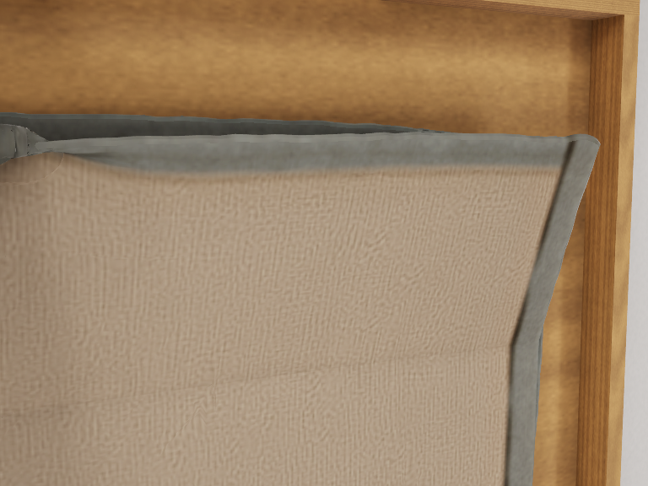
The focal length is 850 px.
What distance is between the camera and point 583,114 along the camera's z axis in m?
0.339

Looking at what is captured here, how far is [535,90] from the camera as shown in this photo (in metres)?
0.327

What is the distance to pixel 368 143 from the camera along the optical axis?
25.1cm

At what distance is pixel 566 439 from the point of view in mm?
353

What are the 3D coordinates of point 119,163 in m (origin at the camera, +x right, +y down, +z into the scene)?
(-0.053, -0.020, 0.219)

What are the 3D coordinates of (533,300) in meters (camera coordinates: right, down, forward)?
(0.078, 0.022, 0.315)

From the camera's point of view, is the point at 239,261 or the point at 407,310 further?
the point at 407,310

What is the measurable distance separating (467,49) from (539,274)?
0.087 m

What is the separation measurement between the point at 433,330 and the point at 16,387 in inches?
5.48

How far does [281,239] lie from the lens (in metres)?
0.253

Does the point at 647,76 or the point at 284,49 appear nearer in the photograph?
the point at 284,49

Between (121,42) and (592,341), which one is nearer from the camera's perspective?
(121,42)

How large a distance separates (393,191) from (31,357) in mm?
116

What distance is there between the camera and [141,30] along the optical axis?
0.256 m

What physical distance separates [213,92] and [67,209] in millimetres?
70

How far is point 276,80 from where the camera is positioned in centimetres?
27.8

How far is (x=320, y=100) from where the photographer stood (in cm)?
28.5
